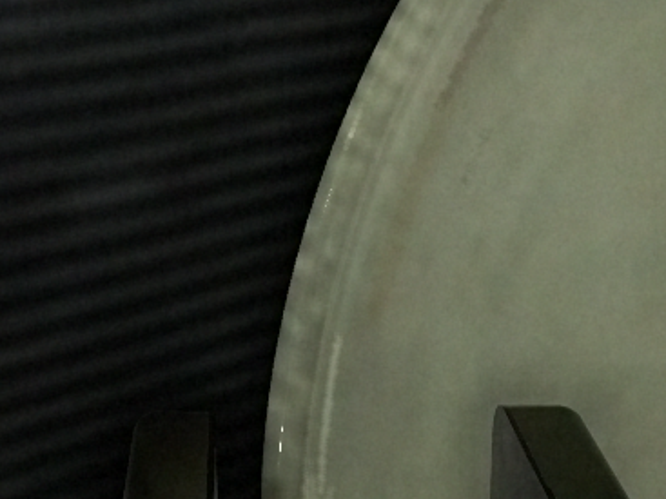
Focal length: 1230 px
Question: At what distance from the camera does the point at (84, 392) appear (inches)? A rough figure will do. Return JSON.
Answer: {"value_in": 4}

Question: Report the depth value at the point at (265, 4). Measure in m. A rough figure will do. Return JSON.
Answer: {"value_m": 0.10}

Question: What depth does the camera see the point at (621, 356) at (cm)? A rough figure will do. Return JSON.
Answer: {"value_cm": 14}

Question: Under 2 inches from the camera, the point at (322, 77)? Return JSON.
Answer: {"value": false}

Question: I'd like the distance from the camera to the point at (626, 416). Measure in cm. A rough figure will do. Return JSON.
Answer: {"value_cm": 14}

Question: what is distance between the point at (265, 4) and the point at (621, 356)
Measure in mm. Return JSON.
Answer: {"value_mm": 62}

